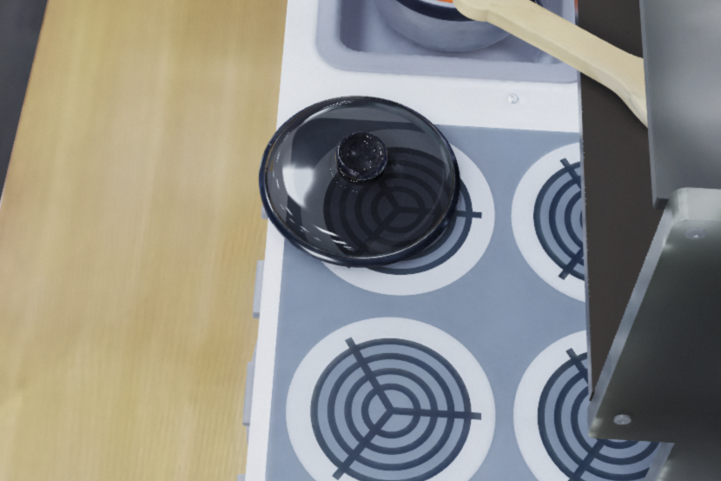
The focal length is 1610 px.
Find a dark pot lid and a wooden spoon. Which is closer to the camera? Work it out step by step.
Dark pot lid: pixel (375, 177), depth ≈ 97.1 cm
Wooden spoon: pixel (571, 45), depth ≈ 78.2 cm
Comparison: 78.2 < 97.1
Closer to the camera: wooden spoon
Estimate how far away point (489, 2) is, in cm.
79.4
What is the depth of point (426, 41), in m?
1.13
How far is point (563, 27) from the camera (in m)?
0.79
